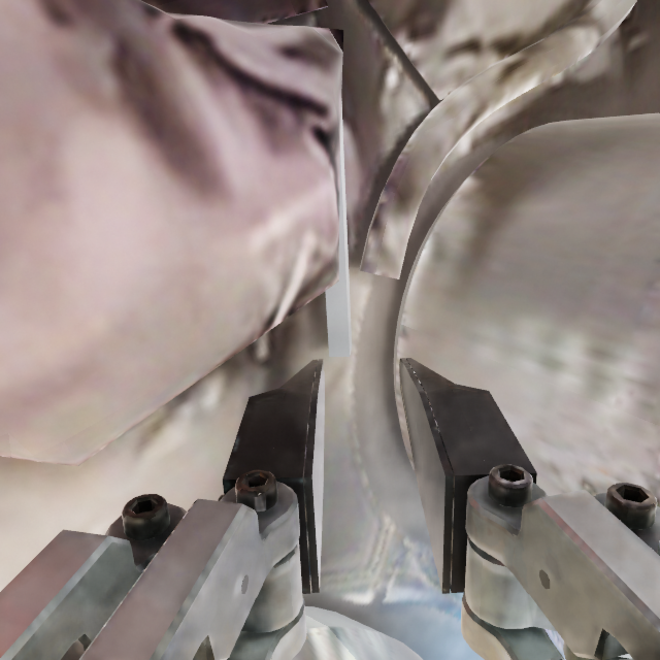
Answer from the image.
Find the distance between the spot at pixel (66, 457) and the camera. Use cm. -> 11.9 cm
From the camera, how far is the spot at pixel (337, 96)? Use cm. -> 13.1 cm
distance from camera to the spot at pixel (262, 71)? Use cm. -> 10.6 cm
